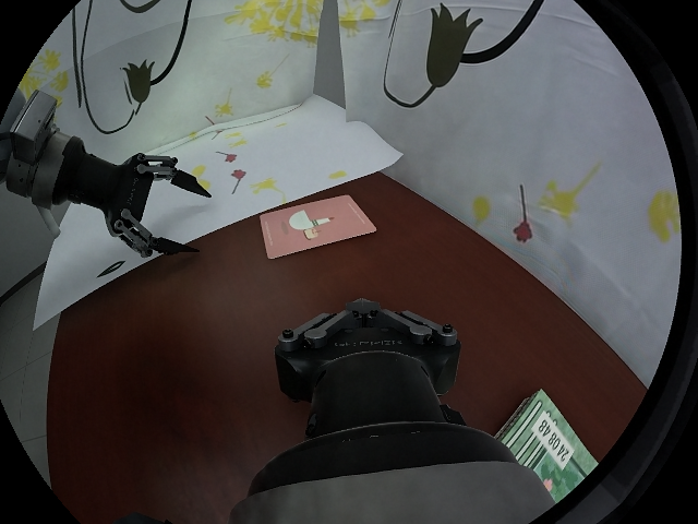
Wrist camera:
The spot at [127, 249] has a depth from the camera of 25.8 centimeters.
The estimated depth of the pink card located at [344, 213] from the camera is 33.8 centimeters.
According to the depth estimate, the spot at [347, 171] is 36.4 centimeters from the camera.
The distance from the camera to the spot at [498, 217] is 27.2 centimeters.
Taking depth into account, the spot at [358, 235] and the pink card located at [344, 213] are 5.1 centimeters apart.
